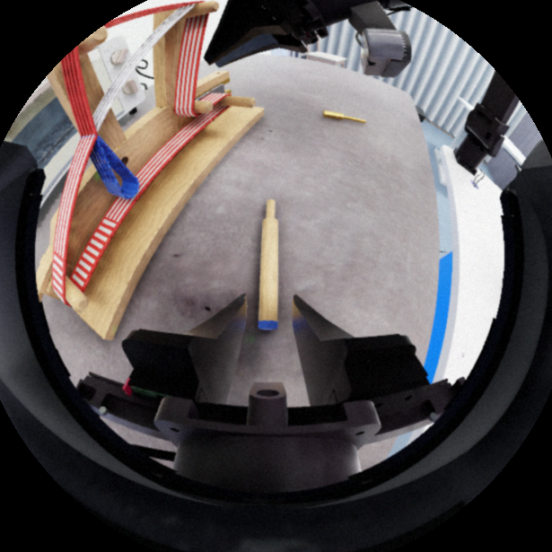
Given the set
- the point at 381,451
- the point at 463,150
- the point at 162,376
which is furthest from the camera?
the point at 463,150

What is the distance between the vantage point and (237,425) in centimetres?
3.6

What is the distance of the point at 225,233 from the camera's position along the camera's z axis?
0.18 meters

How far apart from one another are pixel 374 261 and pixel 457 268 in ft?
0.44

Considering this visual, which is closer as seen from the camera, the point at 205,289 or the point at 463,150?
the point at 205,289

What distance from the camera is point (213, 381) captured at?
0.255 feet

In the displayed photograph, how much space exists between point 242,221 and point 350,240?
0.339 feet

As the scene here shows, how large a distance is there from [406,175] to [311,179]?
14.8cm

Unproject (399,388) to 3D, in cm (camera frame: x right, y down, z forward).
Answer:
(3.9, 3.5, 5.0)

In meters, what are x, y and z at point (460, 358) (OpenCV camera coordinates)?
(0.200, 0.090, 0.148)

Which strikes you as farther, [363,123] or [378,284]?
[363,123]

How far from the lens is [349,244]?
18.4cm

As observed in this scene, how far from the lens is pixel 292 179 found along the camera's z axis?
8.21 inches

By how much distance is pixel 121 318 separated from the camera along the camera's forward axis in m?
0.15

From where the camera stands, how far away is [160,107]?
14.5cm

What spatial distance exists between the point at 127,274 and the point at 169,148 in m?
0.13

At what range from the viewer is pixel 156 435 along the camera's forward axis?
5.2 cm

